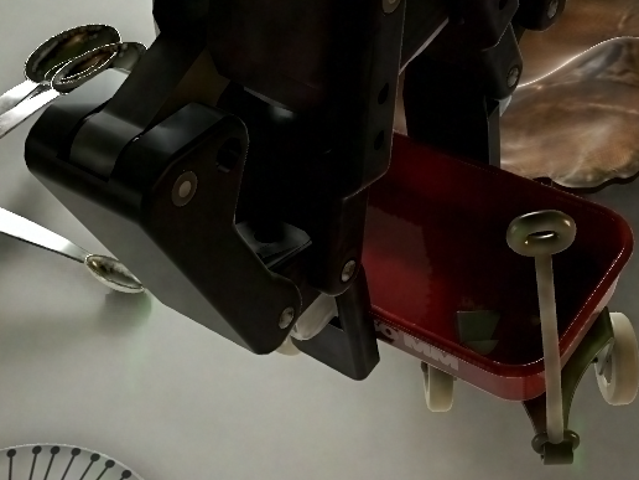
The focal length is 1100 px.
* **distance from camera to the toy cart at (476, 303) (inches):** 9.8
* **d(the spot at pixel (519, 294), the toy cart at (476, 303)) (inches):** 0.4
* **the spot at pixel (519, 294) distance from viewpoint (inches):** 9.8
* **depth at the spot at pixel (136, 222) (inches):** 6.2
